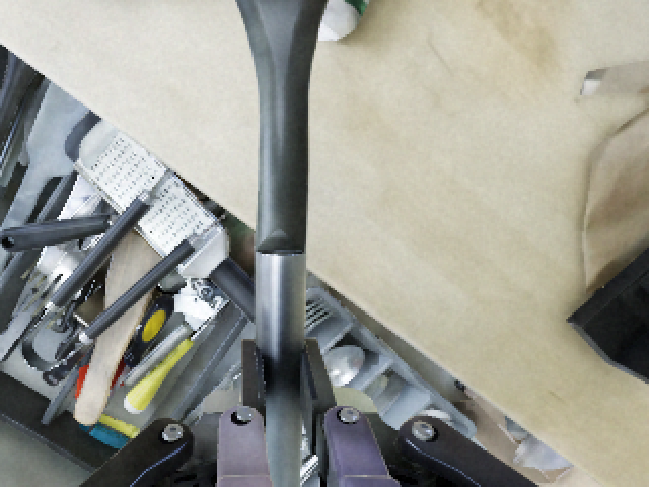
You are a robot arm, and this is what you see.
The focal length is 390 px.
1. What's the range from the camera to the spot at pixel (x=282, y=5)? Tell me briefly.
112 mm, roughly.
2. Is it the spot at pixel (x=548, y=335) or the spot at pixel (x=195, y=23) that's farther from the camera? Answer in a sentence.
The spot at pixel (x=548, y=335) is the farther one.
3. How far from the camera would you say the spot at pixel (x=74, y=307) is? Answer in a sentence.
The depth is 364 mm.
4. Given the spot at pixel (x=138, y=309) and the spot at pixel (x=593, y=374), return the one farther from the camera. Answer in a sentence.
The spot at pixel (x=138, y=309) is the farther one.
5. I'd like the distance from the camera to the spot at pixel (x=428, y=130). Tell me briefly.
Maybe 244 mm.
